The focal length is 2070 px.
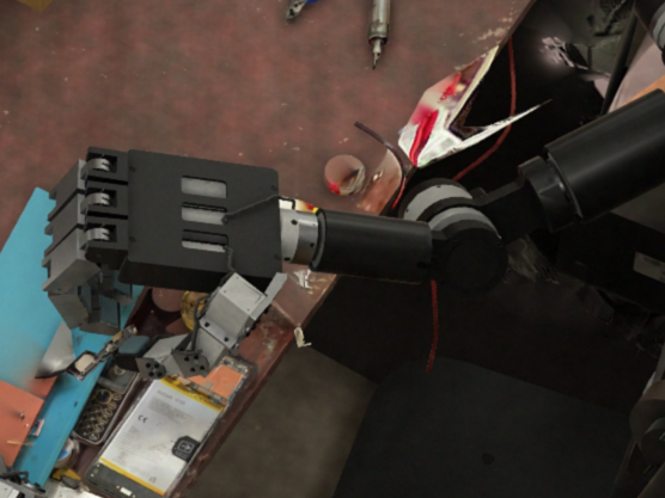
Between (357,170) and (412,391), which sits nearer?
(357,170)

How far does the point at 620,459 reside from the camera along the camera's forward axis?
2.155 m

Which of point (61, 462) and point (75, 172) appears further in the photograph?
point (61, 462)

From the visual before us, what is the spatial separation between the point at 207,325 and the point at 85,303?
0.107 metres

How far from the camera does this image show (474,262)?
1643 mm

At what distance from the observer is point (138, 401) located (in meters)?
1.776

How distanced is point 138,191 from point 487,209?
0.294m

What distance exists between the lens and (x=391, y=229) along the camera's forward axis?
5.292ft

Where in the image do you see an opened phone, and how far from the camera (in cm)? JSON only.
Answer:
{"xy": [134, 446], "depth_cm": 175.2}

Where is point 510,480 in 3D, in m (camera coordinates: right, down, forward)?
(0.184, 0.240, 2.137)

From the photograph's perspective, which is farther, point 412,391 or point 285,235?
point 412,391

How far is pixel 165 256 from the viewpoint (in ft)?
5.065

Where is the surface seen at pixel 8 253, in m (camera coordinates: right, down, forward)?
(-0.282, 0.004, 1.800)

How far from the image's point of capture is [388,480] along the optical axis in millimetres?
2131

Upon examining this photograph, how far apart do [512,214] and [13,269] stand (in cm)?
44.1

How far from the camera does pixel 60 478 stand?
5.697 ft

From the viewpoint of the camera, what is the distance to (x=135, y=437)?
5.762 ft

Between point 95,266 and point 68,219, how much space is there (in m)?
0.047
